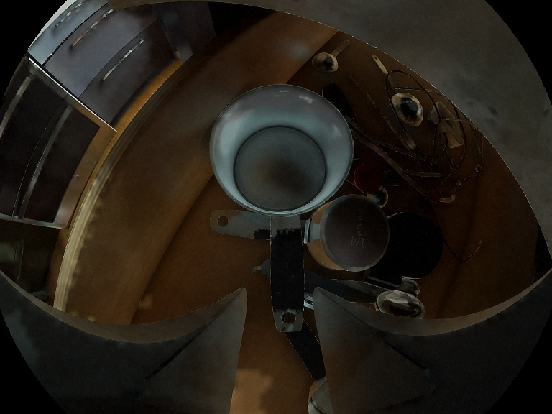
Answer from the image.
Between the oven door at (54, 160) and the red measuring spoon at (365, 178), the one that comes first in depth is the red measuring spoon.
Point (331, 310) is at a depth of 7.2 cm.
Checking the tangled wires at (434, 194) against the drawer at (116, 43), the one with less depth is the tangled wires.
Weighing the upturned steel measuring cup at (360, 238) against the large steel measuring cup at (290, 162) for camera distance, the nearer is the upturned steel measuring cup.
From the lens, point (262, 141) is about 15.9 cm away.
